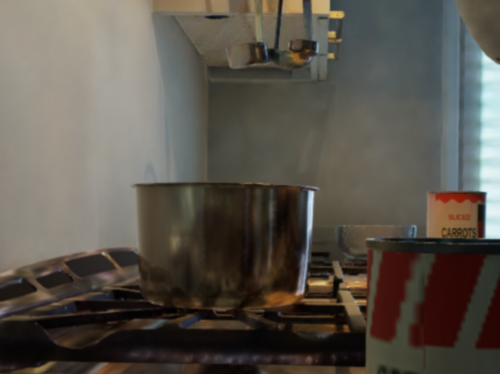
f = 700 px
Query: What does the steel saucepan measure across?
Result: about 10 cm
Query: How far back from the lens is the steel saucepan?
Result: about 56 cm
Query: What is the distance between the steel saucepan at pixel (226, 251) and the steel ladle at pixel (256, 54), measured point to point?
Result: about 69 cm
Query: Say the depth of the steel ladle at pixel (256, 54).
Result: about 118 cm
